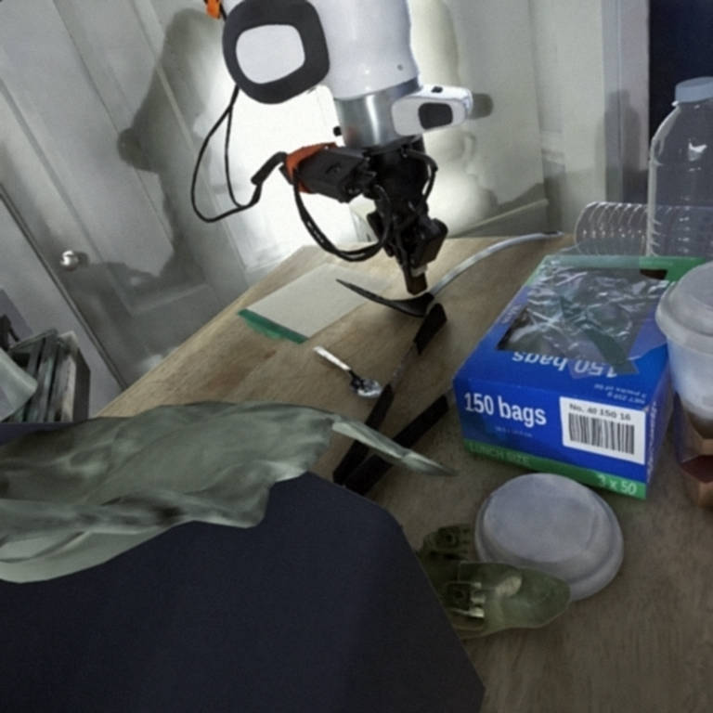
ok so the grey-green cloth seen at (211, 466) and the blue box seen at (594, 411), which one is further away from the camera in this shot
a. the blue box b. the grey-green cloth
a.
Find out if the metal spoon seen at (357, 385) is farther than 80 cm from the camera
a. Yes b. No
b.
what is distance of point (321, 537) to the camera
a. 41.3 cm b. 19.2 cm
b.
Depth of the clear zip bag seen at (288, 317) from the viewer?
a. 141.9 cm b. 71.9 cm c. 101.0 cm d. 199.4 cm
b.
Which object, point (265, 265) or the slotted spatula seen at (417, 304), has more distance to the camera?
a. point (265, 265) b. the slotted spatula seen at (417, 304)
a.
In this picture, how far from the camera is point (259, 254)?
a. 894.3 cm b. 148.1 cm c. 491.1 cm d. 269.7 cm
b.
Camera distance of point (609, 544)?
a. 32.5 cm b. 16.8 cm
a.
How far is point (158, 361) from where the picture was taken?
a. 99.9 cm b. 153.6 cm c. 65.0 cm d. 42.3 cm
b.
